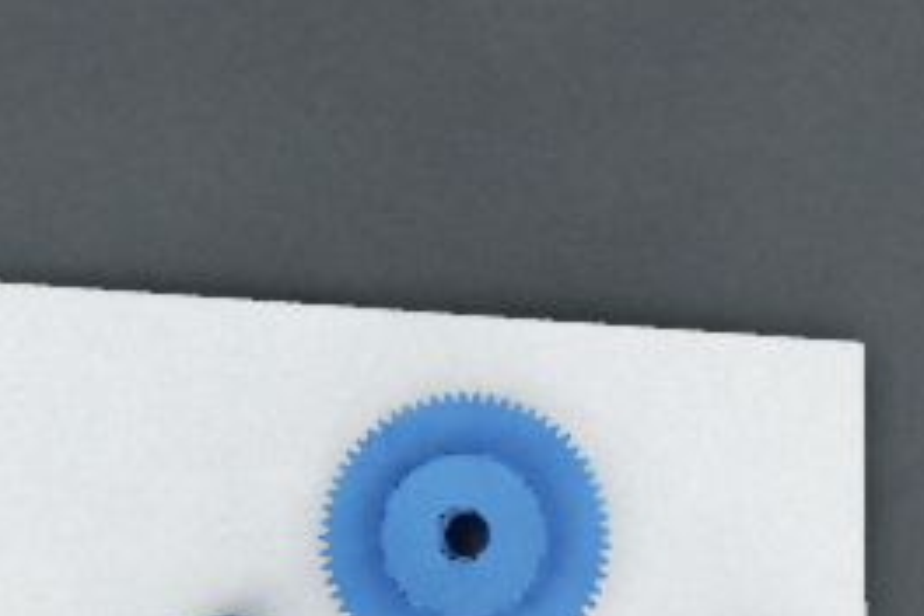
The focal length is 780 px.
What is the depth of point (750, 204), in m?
0.199
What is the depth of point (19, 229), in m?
0.198
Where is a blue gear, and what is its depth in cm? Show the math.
Location: (547, 565)
Opposite edges: (318, 539), (602, 539)
Span in pixels = 602 − 318 = 284 px
Real span ≈ 6.1 cm
Distance from the camera = focal length × real span / span in pixels = 780 × 6.1 / 284 = 16.8 cm
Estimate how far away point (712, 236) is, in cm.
19.8
